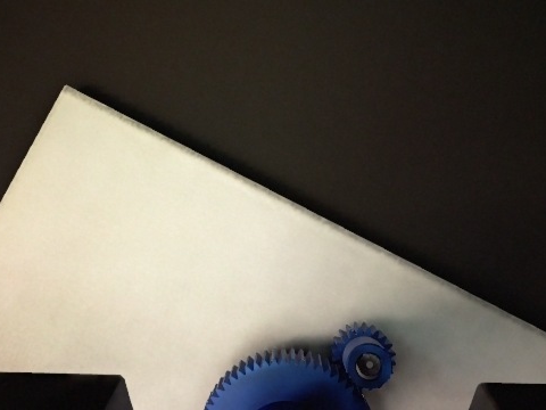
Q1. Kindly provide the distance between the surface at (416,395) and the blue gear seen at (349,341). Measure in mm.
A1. 35

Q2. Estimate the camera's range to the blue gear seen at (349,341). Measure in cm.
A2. 15.8

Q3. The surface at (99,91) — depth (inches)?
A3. 7.4

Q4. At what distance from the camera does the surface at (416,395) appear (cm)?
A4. 16.6

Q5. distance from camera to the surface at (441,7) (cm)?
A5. 18.4

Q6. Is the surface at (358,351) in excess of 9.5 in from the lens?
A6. no

